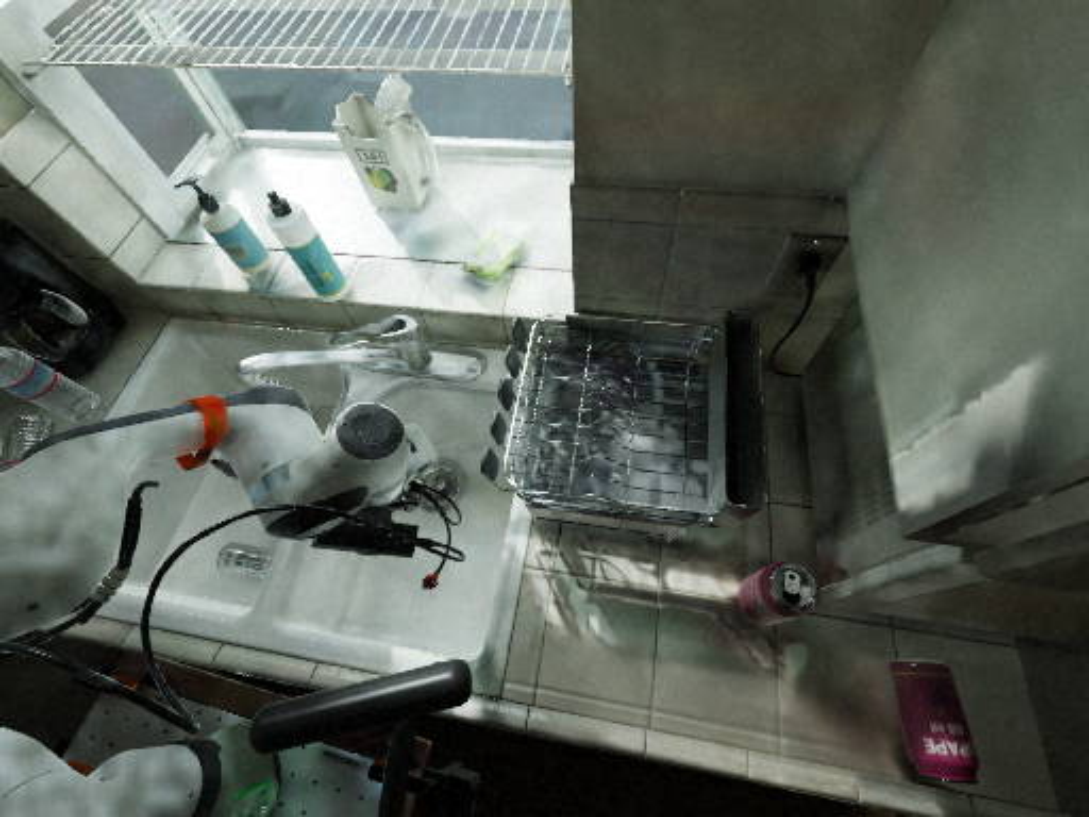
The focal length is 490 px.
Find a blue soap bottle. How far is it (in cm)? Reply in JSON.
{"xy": [288, 232], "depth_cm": 76.3}
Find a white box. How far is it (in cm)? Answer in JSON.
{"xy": [366, 143], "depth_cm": 88.4}
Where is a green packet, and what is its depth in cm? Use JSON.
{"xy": [494, 245], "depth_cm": 91.9}
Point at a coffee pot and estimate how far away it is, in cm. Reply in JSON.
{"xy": [35, 313], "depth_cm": 89.1}
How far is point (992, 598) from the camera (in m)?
0.50
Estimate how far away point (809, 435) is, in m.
0.77
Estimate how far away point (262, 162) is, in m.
1.12
